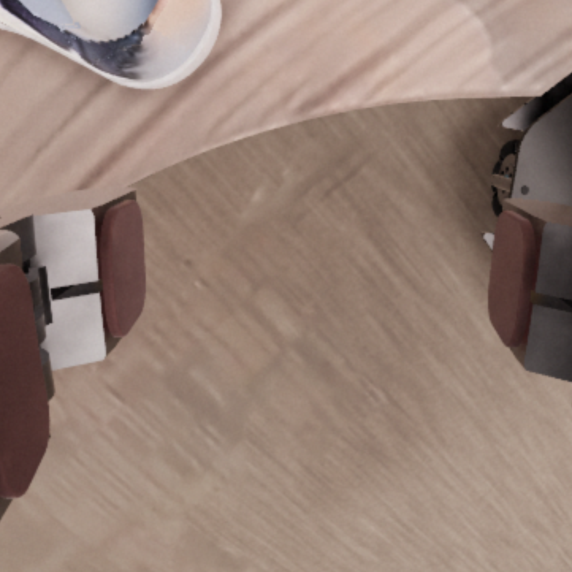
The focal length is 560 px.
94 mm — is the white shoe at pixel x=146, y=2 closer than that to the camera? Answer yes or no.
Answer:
No.
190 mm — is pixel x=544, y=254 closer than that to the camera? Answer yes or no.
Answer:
Yes.
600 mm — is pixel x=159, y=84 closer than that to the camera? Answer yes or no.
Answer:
Yes.
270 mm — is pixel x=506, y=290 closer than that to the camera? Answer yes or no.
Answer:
Yes.
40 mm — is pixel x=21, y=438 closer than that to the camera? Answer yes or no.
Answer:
No.
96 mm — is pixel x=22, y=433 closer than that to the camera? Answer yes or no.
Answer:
Yes.
